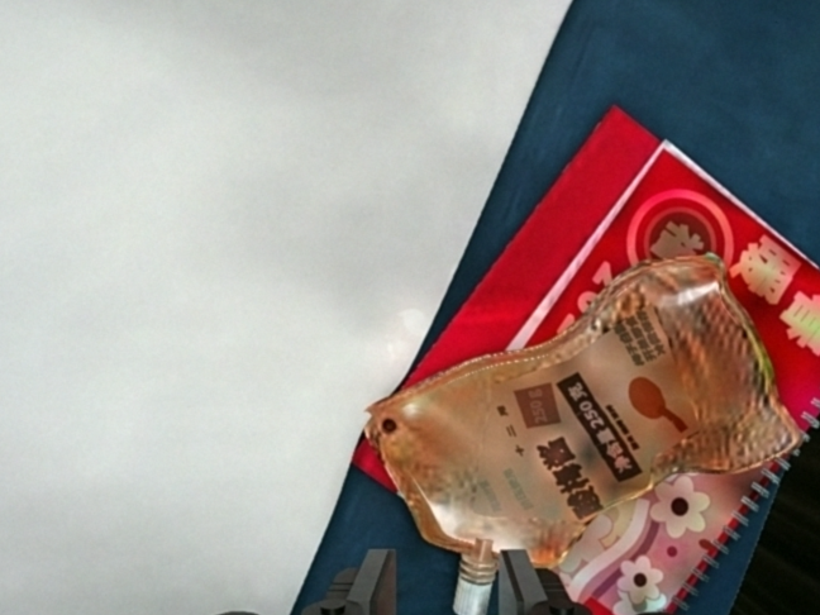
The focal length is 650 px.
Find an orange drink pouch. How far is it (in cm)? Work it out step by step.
Location: (499, 465)
Opposite edges: (408, 507), (759, 335)
Span in the image = √((759 - 408)² + (507 - 335)²) = 391 px
Actual span ≈ 17.8 cm
Distance from the camera = focal length · actual span / span in the image = 650 · 17.8 / 391 = 29.6 cm
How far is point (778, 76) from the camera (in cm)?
31.9
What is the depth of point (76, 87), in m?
0.282
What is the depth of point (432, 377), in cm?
29.7
